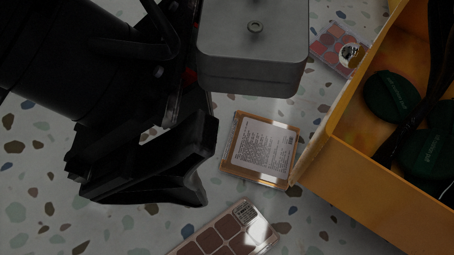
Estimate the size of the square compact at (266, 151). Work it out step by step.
Physical span ≈ 7.0 cm
Edge pixels: (227, 140), (293, 160)
Span in the image = √((293 - 227)² + (160 - 140)²) = 69 px
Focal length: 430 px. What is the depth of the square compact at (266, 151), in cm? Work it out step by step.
Depth = focal length × physical span / span in the image = 430 × 7.0 / 69 = 43.6 cm
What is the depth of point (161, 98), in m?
0.187
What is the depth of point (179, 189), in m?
0.274
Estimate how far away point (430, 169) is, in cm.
31.8
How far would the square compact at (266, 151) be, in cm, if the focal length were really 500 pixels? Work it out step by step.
Depth = focal length × physical span / span in the image = 500 × 7.0 / 69 = 50.7 cm
